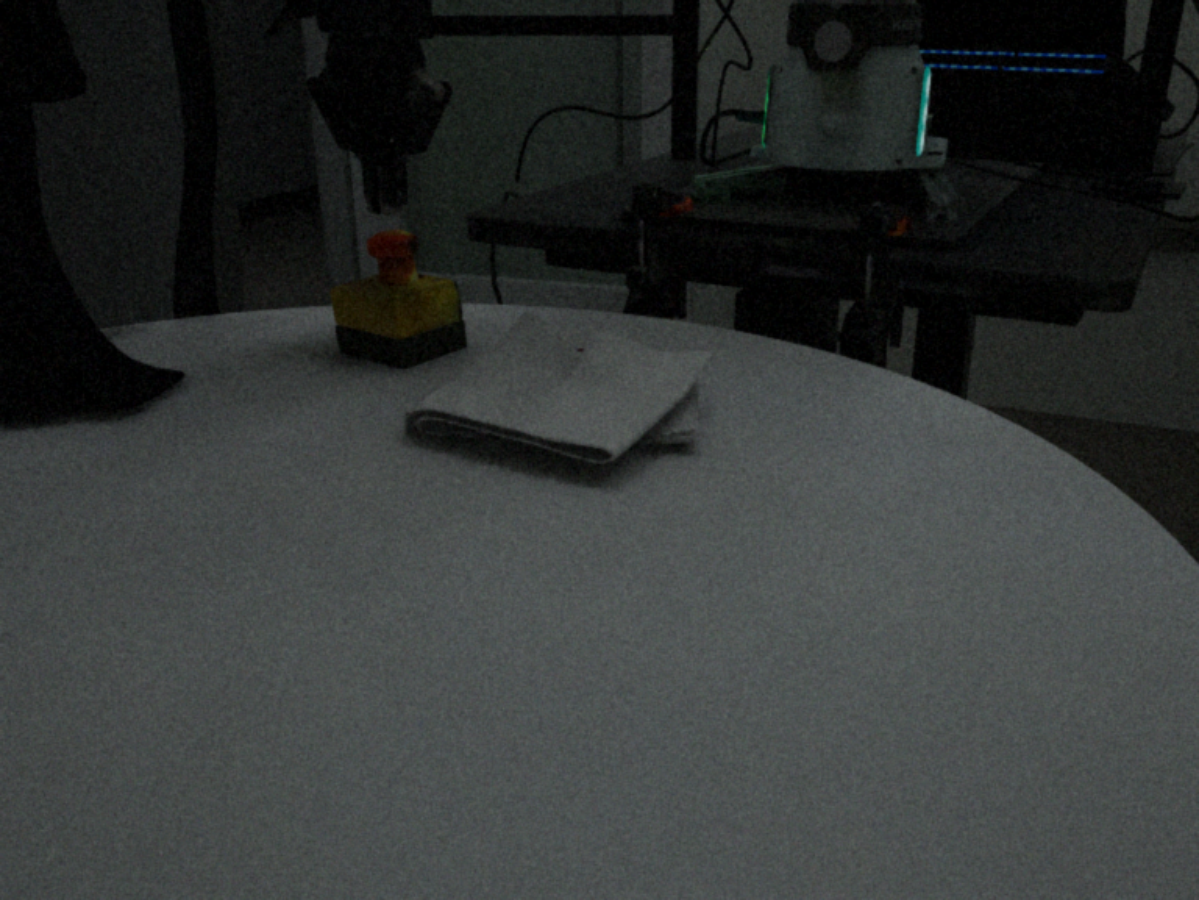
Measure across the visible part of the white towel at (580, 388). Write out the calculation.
Real size ≈ 15.8 cm
Endpoints: (460, 373), (697, 404)
Size in pixels = √((697 − 460)² + (404 − 373)²) = 239 px
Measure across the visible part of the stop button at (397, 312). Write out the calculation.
Real size ≈ 10.6 cm
Endpoints: (384, 231), (407, 368)
Size in pixels = √((407 − 384)² + (368 − 231)²) = 139 px
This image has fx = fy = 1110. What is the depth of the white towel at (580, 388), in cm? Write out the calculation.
Depth = focal length × real size ÷ size in pixels = 1110 × 15.8 ÷ 239 = 73.4 cm
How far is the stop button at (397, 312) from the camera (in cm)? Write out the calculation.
Depth = focal length × real size ÷ size in pixels = 1110 × 10.6 ÷ 139 = 84.6 cm
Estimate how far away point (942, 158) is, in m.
1.025
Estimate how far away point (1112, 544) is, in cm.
55.9
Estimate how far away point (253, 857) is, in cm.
36.2
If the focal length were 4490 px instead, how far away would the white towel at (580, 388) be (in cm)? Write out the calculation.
Depth = focal length × real size ÷ size in pixels = 4490 × 15.8 ÷ 239 = 296.8 cm
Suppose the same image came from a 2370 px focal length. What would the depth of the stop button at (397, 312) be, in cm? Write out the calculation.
Depth = focal length × real size ÷ size in pixels = 2370 × 10.6 ÷ 139 = 180.7 cm
